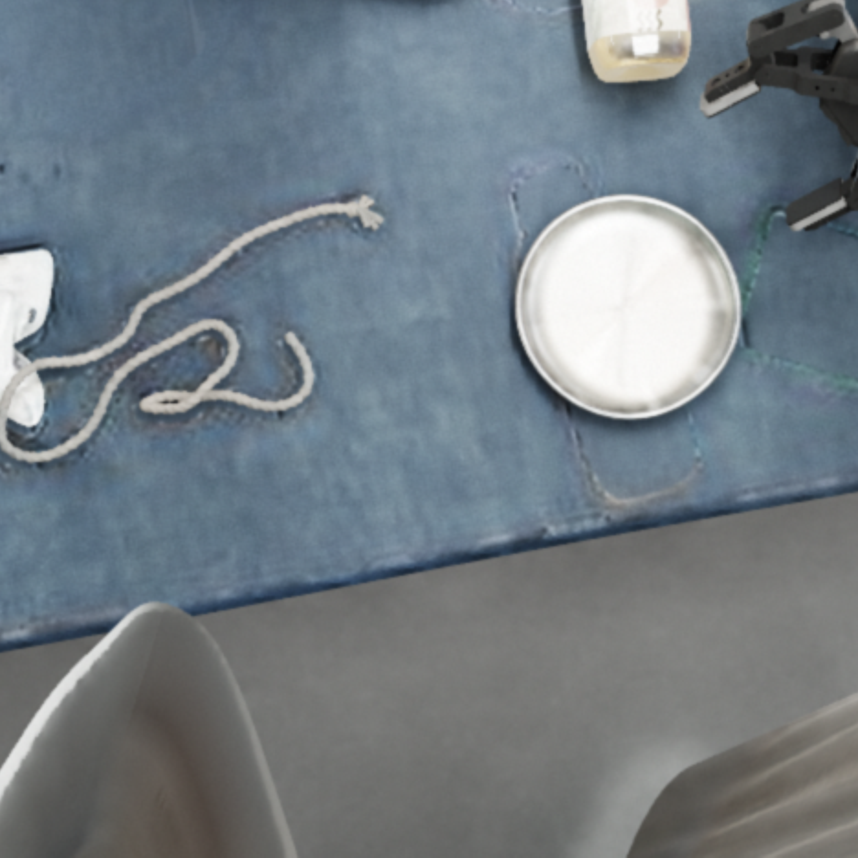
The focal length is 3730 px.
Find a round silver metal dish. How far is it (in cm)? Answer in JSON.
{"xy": [613, 336], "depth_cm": 225.9}
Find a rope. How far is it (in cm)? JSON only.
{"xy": [189, 398], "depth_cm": 219.5}
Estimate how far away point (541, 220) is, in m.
2.27
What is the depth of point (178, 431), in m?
2.20
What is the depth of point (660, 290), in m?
2.27
